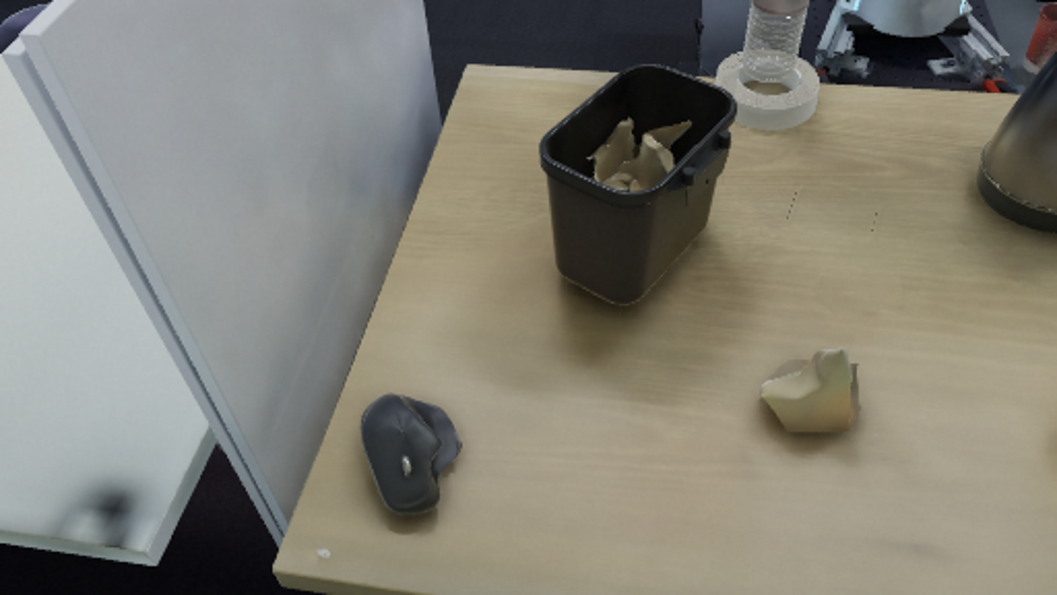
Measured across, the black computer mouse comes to 8.5 cm.
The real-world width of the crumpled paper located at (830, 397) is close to 8.8 cm.
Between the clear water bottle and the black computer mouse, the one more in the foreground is the black computer mouse.
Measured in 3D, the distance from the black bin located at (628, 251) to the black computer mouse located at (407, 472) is 28.1 cm.
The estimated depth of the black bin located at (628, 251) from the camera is 80.3 cm.
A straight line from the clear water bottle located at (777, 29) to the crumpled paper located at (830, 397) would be 47.2 cm long.
